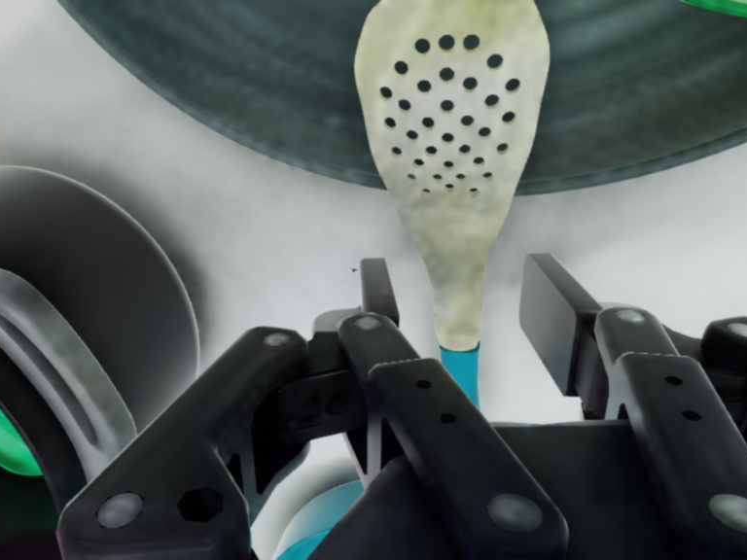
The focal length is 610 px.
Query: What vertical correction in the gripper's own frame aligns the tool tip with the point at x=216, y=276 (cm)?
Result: down: 1.3 cm
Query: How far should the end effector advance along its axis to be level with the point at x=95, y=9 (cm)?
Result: 1.0 cm
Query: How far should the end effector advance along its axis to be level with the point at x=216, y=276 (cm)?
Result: 3.6 cm
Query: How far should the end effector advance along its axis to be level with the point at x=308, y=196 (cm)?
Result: 2.9 cm
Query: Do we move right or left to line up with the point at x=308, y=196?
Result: left
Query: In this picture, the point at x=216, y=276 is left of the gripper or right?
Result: left
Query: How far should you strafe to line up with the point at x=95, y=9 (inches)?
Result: left: 3.6 in
